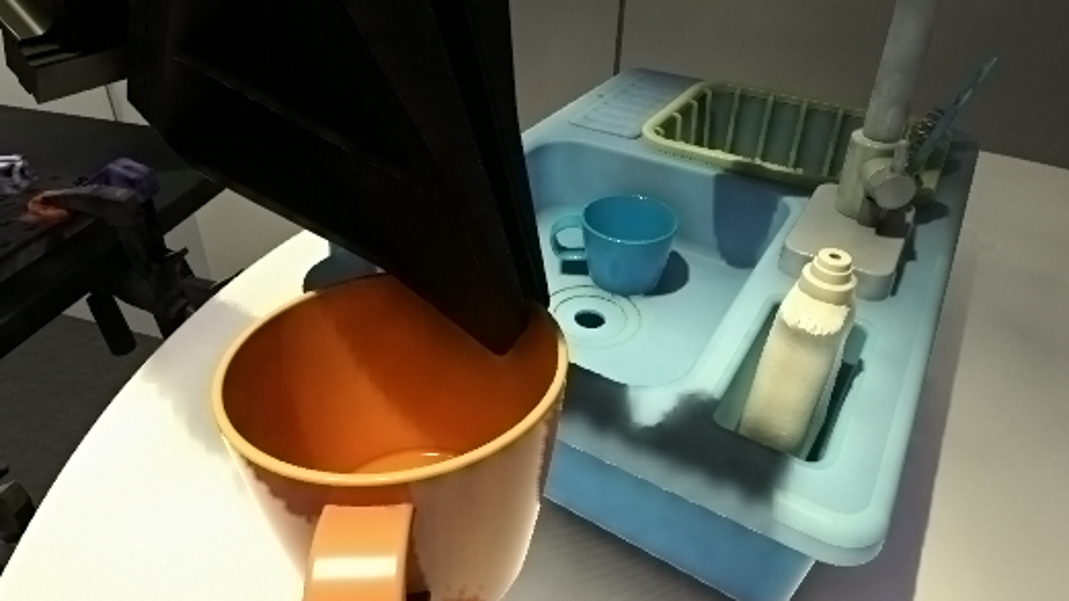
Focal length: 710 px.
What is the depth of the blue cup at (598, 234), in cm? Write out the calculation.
True size ≈ 7.0 cm
Edge pixels: (558, 219), (666, 259)
Size in the image = √((666 - 558)² + (259 - 219)²) = 115 px
Depth = focal length · true size / size in the image = 710 · 7.0 / 115 = 43.2 cm
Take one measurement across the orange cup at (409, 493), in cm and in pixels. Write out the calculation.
True size ≈ 4.4 cm
Edge pixels: (273, 535), (553, 449)
Size in the image = √((553 - 273)² + (535 - 449)²) = 293 px
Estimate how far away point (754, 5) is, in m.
1.017
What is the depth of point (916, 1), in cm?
31.0
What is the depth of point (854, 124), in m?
0.518
